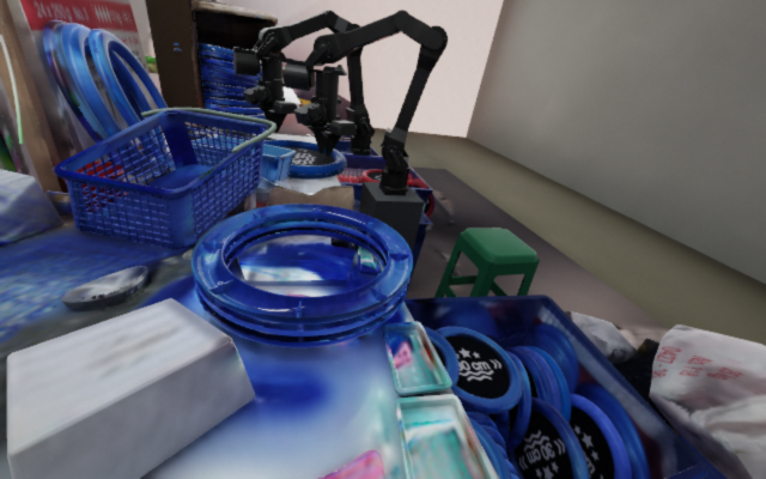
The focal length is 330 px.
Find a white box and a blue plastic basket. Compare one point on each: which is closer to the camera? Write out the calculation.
White box: at (163, 364), depth ≈ 25.6 cm
Blue plastic basket: at (184, 207), depth ≈ 47.5 cm
Depths: 25.6 < 47.5
Answer: white box
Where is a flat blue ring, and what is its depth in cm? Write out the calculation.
Pixel: (206, 272)
Opposite edges: (191, 264), (412, 264)
Span in the image = 412 − 191 = 221 px
Physical span ≈ 30.3 cm
Depth = focal length × physical span / span in the image = 330 × 30.3 / 221 = 45.2 cm
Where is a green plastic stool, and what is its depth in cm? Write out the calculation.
Pixel: (502, 246)
Opposite edges: (447, 263), (539, 260)
Span in the image = √((539 − 447)² + (263 − 260)²) = 92 px
Physical span ≈ 40.1 cm
Depth = focal length × physical span / span in the image = 330 × 40.1 / 92 = 143.8 cm
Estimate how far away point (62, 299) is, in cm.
38.7
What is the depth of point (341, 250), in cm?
58.3
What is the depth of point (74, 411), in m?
0.216
